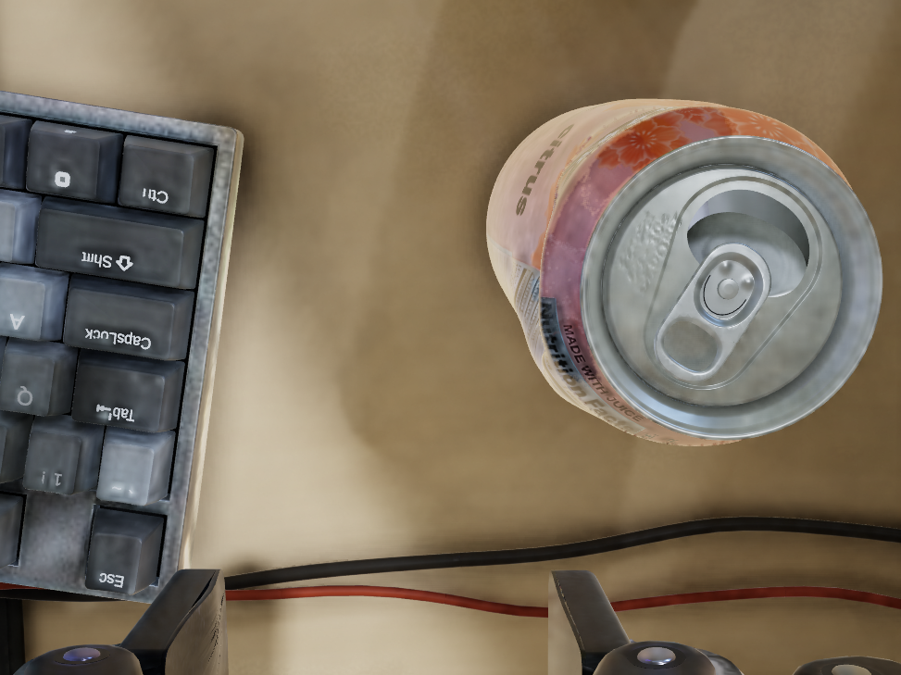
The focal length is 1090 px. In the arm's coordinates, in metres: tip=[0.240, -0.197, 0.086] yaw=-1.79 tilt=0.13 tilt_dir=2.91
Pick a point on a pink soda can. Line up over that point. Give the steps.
Pink soda can: pixel (706, 299)
Where the gripper would land: (407, 386)
Gap right in the picture ≈ 0.056 m
Gap up in the picture ≈ 0.045 m
Picture right, in the arm's axes = (cos(yaw), sin(yaw)) = (cos(-1.79), sin(-1.79)) = (-0.217, -0.976)
Picture up, in the arm's axes = (-sin(yaw), cos(yaw)) = (0.976, -0.217)
Move = gap right × picture right + gap up × picture up = 0.056 × (-0.217, -0.976) + 0.045 × (0.976, -0.217) = (0.032, -0.064) m
Goal = tip + move = (0.240, -0.197) + (0.032, -0.064) = (0.272, -0.261) m
Length of the move = √(0.032² + (-0.064)²) = 0.072 m
Lined up before the move (within 0.02 m)? 0.072 ≥ 0.02, so no
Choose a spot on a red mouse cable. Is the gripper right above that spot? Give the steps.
Red mouse cable: pixel (294, 592)
Where the gripper would land: (407, 386)
Gap right in the picture ≈ -0.033 m
Gap up in the picture ≈ -0.060 m
Picture right, in the arm's axes = (cos(yaw), sin(yaw)) = (cos(-1.79), sin(-1.79)) = (-0.217, -0.976)
Picture up, in the arm's axes = (-sin(yaw), cos(yaw)) = (0.976, -0.217)
Move = gap right × picture right + gap up × picture up = -0.033 × (-0.217, -0.976) + (-0.060) × (0.976, -0.217) = (-0.051, 0.045) m
Goal = tip + move = (0.240, -0.197) + (-0.051, 0.045) = (0.189, -0.152) m
Length of the move = √((-0.051)² + 0.045²) = 0.068 m
Lined up (within 0.02 m)? 0.068 ≥ 0.02, so no
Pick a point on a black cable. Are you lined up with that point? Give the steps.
Black cable: pixel (611, 543)
Where the gripper would land: (407, 386)
Gap right in the picture ≈ 0.060 m
Gap up in the picture ≈ -0.046 m
Picture right, in the arm's axes = (cos(yaw), sin(yaw)) = (cos(-1.79), sin(-1.79)) = (-0.217, -0.976)
Picture up, in the arm's axes = (-sin(yaw), cos(yaw)) = (0.976, -0.217)
Move = gap right × picture right + gap up × picture up = 0.060 × (-0.217, -0.976) + (-0.046) × (0.976, -0.217) = (-0.058, -0.049) m
Goal = tip + move = (0.240, -0.197) + (-0.058, -0.049) = (0.182, -0.246) m
Length of the move = √((-0.058)² + (-0.049)²) = 0.076 m
Lined up (within 0.02 m)? 0.076 ≥ 0.02, so no
